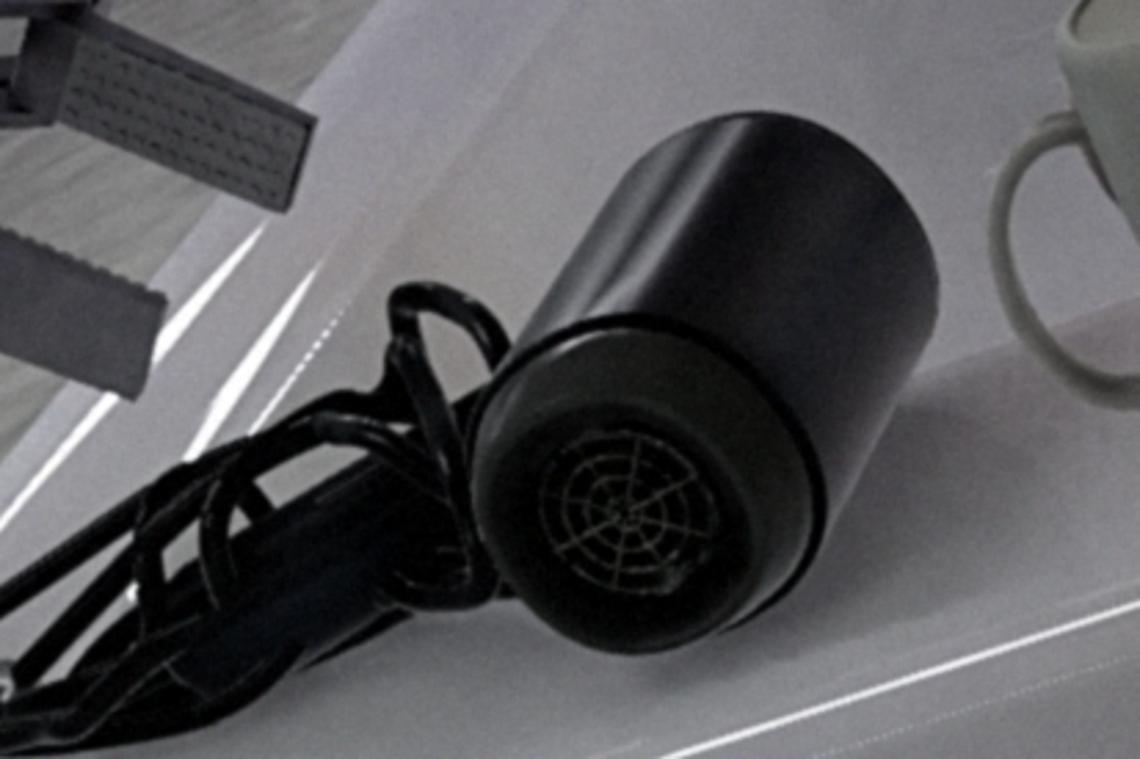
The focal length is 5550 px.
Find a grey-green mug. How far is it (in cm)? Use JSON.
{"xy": [1105, 48], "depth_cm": 99.5}
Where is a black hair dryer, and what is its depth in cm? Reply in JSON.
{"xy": [752, 440], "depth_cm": 106.0}
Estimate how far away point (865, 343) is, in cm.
110.6
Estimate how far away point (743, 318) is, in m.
1.07
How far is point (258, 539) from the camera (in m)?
1.18
